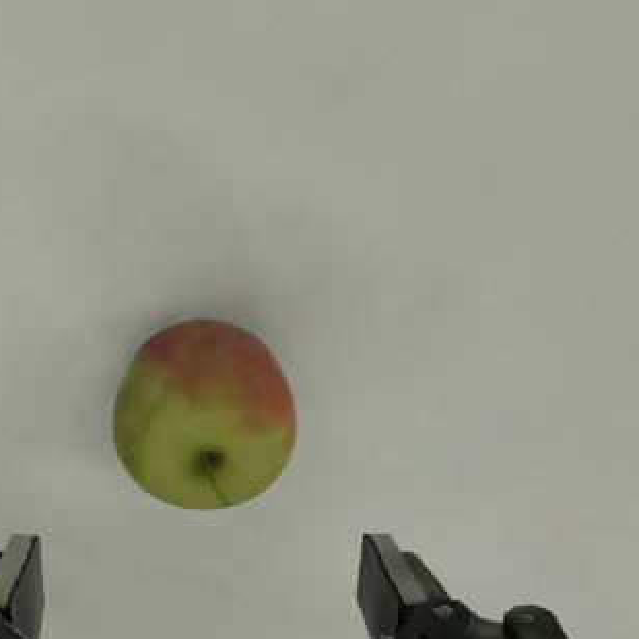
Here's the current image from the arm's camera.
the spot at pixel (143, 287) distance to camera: 0.275 m
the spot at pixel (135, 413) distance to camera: 0.234 m
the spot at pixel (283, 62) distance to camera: 0.242 m
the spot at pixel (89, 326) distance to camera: 0.279 m
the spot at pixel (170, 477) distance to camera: 0.240 m
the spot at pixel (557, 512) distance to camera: 0.380 m
